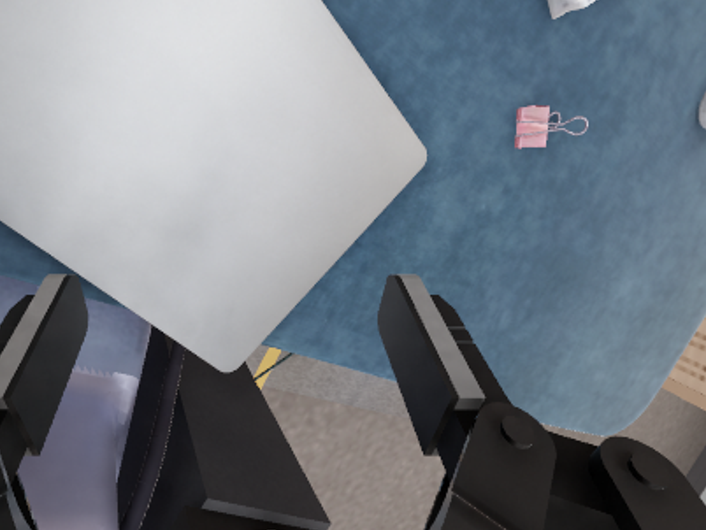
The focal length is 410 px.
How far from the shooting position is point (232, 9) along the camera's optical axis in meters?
0.191

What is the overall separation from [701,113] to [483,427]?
52.6 cm

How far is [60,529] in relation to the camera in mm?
265

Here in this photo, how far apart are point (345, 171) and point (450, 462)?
0.203 m

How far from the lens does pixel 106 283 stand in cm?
21.2

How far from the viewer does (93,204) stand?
189mm

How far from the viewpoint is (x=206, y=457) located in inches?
14.90

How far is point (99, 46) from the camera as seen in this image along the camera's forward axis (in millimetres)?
160

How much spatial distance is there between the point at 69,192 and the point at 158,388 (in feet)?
1.140

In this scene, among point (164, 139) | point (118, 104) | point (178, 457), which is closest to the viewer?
point (118, 104)

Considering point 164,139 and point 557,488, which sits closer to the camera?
point 557,488

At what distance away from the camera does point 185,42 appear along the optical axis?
183mm

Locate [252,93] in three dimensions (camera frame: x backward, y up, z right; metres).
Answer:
(-0.215, 0.099, -0.060)

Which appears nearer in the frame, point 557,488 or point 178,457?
point 557,488

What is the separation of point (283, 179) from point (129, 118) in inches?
3.95

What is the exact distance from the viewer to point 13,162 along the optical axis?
0.521 feet

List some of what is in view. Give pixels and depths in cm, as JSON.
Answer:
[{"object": "pink binder clip", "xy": [531, 128], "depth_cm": 36.3}, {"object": "silver laptop", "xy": [21, 37], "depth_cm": 14.0}]

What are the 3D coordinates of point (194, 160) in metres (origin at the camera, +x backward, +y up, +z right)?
(-0.211, 0.060, -0.093)
